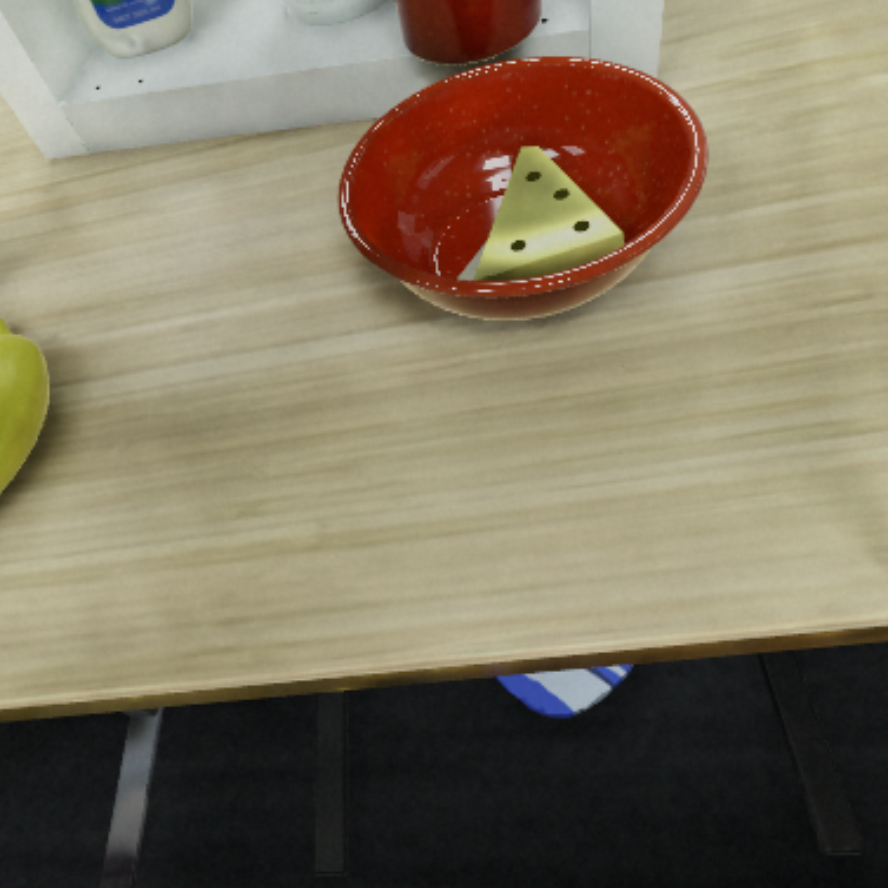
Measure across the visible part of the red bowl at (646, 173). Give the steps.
Real size ≈ 15.5 cm
Opposite edges: (353, 244), (704, 128)
Size in the image = sqrt((704 - 353)^2 + (244 - 128)^2) = 370 px
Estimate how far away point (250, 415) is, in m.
0.352
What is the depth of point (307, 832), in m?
1.184
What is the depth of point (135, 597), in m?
0.310
